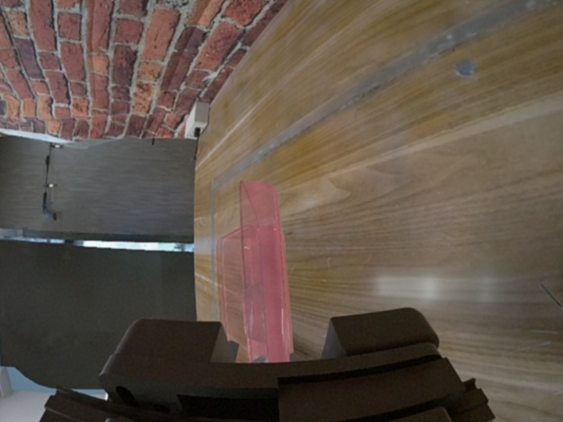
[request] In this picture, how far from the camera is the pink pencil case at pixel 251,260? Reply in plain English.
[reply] Measured from the camera, the pink pencil case at pixel 251,260 is 138 mm away.
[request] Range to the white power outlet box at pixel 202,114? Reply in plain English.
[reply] From the lens, the white power outlet box at pixel 202,114 is about 747 mm away.
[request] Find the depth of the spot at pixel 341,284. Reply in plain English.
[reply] From the viewpoint of this photo, the spot at pixel 341,284 is 269 mm away.
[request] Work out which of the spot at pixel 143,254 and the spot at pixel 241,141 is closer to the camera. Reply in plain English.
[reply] For the spot at pixel 143,254 versus the spot at pixel 241,141, closer to the camera is the spot at pixel 241,141.
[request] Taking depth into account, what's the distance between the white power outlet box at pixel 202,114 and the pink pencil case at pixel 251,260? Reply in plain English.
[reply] Straight-line distance, the white power outlet box at pixel 202,114 to the pink pencil case at pixel 251,260: 717 mm.
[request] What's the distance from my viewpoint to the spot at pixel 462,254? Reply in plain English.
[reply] In camera coordinates, the spot at pixel 462,254 has a depth of 161 mm.
